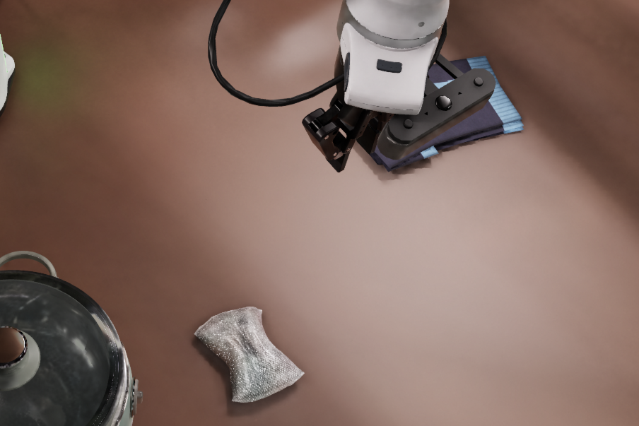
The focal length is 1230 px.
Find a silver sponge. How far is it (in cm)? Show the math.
Pixel: (247, 362)
Endpoints: (225, 311), (272, 394)
Span in pixels = √((272 - 225)² + (394 - 311)²) = 95 px
Actual span ≈ 11.9 cm
Distance from the camera = focal length · actual span / span in pixels = 1230 · 11.9 / 95 = 154.1 cm
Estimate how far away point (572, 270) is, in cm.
164.1
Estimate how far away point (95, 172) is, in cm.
161.3
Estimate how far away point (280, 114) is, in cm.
172.1
